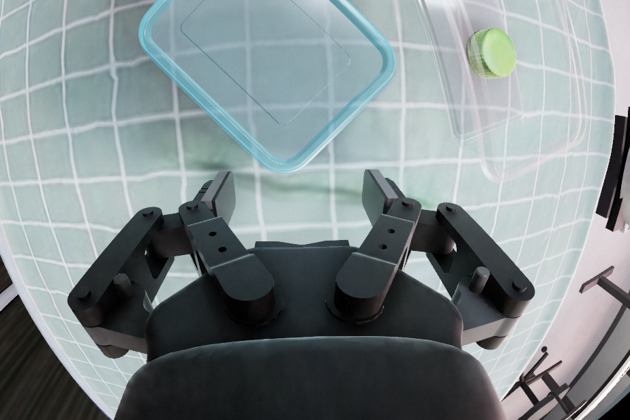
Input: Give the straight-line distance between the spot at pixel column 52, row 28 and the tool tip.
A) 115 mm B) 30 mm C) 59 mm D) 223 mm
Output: D)
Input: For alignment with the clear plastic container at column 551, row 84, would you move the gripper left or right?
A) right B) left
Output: A)
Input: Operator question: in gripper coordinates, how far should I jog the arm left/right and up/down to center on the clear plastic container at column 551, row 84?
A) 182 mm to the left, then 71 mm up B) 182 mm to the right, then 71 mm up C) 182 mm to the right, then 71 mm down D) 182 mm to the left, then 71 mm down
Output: B)
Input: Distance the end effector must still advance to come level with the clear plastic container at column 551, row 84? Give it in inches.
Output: 0.3 in.
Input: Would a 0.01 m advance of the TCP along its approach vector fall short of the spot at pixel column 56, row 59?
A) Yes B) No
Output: A)
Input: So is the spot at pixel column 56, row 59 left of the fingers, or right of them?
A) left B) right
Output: A)
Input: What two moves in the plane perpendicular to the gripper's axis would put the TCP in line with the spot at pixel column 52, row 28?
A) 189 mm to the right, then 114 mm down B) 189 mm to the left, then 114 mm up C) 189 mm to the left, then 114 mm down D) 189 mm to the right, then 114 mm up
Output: B)
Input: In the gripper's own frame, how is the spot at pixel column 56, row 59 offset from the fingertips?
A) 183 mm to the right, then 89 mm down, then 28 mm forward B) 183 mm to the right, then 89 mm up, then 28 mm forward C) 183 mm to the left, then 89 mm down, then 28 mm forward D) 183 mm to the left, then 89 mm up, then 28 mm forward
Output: D)
